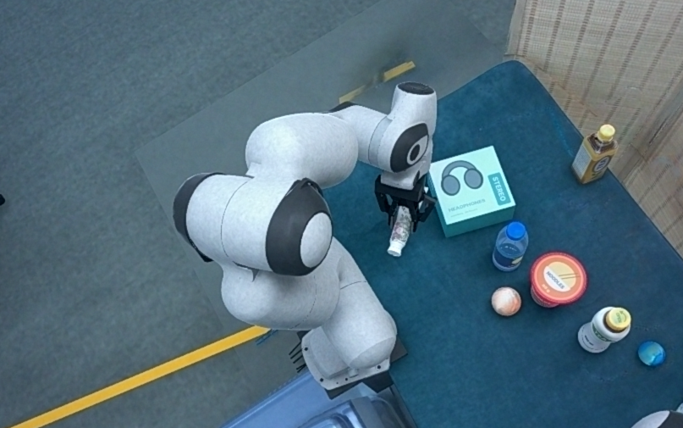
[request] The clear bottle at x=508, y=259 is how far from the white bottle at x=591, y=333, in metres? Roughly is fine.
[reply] 0.2 m
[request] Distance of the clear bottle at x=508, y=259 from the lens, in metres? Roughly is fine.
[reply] 1.2 m
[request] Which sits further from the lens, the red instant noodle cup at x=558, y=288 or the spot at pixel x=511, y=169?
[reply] the spot at pixel x=511, y=169
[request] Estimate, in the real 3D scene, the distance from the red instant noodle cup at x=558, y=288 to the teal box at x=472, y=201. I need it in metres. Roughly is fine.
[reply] 0.3 m
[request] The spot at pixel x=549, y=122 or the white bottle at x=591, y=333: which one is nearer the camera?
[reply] the white bottle at x=591, y=333
